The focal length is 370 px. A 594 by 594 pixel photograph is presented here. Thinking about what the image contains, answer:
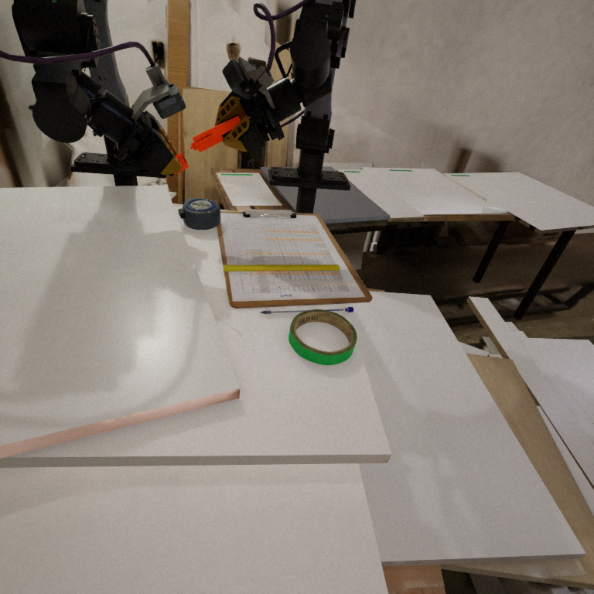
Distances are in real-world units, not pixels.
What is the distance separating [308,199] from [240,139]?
39.8cm

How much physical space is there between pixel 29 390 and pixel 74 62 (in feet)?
1.353

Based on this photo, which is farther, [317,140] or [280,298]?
[317,140]

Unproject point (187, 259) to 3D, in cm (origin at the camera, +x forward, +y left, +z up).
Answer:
(57.9, 17.3, 5.9)

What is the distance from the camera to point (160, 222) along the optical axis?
664 mm

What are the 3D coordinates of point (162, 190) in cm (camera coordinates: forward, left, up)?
(77.5, 28.6, 22.5)

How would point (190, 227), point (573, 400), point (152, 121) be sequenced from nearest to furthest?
point (152, 121) < point (190, 227) < point (573, 400)

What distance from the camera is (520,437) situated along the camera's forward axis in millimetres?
648

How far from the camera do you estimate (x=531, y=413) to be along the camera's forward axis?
69.3cm

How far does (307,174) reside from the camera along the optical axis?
36.56 inches

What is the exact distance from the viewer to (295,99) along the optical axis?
1.953 ft

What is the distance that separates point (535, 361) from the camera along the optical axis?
930 millimetres

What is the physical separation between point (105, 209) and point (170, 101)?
0.820ft

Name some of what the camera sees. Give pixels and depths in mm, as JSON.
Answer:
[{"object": "ballpoint pen", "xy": [289, 312], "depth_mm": 528}, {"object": "green tape roll", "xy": [331, 358], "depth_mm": 456}, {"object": "tape measure", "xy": [203, 211], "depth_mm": 675}, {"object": "yellow tube", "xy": [315, 267], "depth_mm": 631}, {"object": "clipboard", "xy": [305, 237], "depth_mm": 724}, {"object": "orange highlighter", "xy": [214, 135], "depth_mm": 616}]

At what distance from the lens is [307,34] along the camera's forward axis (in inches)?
20.12

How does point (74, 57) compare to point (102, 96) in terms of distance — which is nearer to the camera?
point (74, 57)

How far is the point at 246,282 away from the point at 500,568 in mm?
525

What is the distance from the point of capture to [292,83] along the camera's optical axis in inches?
23.47
